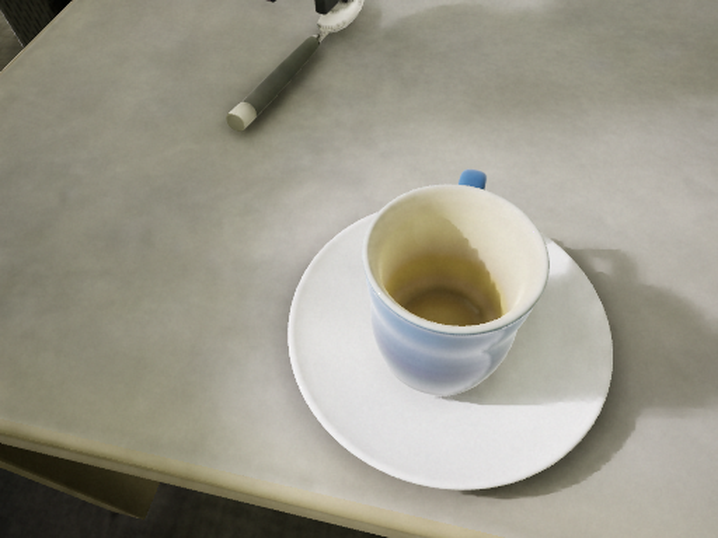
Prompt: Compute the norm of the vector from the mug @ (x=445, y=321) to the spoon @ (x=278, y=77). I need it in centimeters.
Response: 20.9 cm

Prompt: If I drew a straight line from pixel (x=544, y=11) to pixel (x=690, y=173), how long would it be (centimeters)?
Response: 18.0 cm

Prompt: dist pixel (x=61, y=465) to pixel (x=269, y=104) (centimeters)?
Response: 36.1 cm

